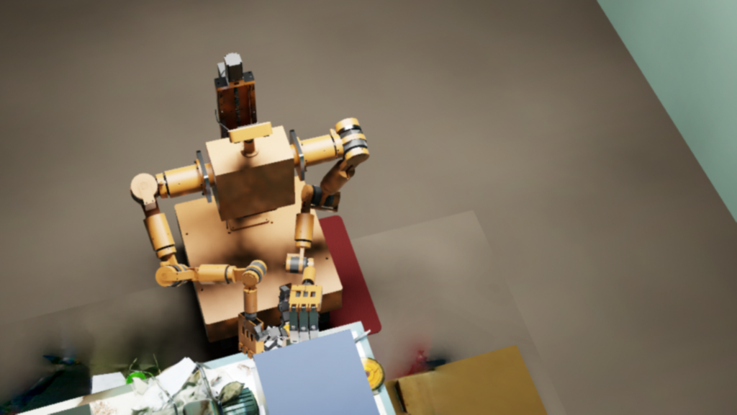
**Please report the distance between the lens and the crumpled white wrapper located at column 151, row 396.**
3.80 m.

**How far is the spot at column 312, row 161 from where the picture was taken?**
3.86 m.

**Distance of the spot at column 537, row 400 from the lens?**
4.27 m.

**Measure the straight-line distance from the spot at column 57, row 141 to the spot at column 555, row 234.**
2.46 m.

